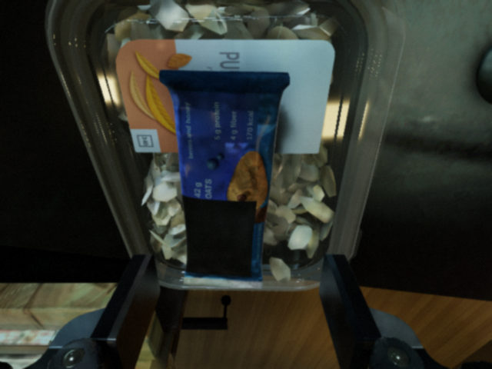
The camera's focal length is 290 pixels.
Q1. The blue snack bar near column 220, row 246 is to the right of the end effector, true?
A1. Nope

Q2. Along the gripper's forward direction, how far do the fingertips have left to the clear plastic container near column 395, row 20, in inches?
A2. Approximately 1.0 in.

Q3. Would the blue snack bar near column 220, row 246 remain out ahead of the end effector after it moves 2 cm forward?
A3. Yep

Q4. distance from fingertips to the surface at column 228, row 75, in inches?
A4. 2.9 in from the fingertips.

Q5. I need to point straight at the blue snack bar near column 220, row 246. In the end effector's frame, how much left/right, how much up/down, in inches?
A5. The gripper should go 0.5 in to the left and 0.8 in down.

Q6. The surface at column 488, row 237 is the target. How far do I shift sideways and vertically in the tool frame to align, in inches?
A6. The sideways and vertical offset from the gripper's axis to the surface at column 488, row 237 is 8.8 in to the right and 3.0 in down.

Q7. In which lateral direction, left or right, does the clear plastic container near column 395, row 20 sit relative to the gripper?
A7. right

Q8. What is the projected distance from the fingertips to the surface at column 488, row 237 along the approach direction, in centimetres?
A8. Something like 12.0 cm.

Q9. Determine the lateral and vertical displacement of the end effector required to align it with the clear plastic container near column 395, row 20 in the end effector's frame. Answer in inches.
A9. In the gripper's own frame, pointing the fingers straight at the clear plastic container near column 395, row 20 calls for a shift of 2.3 in to the right and 3.6 in up.

